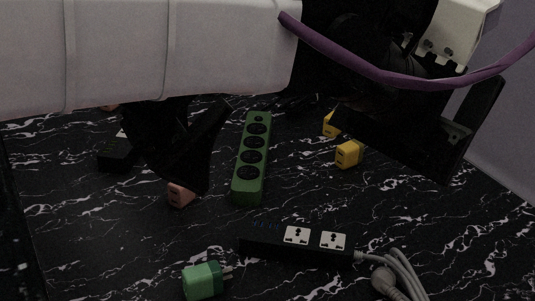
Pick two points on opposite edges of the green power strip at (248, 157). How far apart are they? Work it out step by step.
Real span: about 4.8 cm
Edge pixels: (237, 156), (266, 160)
Span in the image = sqrt((266 - 237)^2 + (160 - 156)^2) = 29 px
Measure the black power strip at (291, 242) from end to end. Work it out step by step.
Real span: about 17.1 cm
Edge pixels: (238, 235), (362, 253)
Span in the image = sqrt((362 - 238)^2 + (253 - 235)^2) = 125 px
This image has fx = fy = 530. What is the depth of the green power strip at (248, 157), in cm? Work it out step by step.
Distance from the camera = focal length * real span / span in the image = 530 * 4.8 / 29 = 87.7 cm
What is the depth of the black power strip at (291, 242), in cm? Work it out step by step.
Distance from the camera = focal length * real span / span in the image = 530 * 17.1 / 125 = 72.5 cm
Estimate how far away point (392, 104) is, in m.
0.39
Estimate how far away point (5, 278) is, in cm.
65.8
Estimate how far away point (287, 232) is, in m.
0.72
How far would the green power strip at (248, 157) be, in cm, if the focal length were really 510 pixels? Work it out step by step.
Distance from the camera = focal length * real span / span in the image = 510 * 4.8 / 29 = 84.4 cm
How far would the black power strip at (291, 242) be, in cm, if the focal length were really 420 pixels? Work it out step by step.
Distance from the camera = focal length * real span / span in the image = 420 * 17.1 / 125 = 57.5 cm
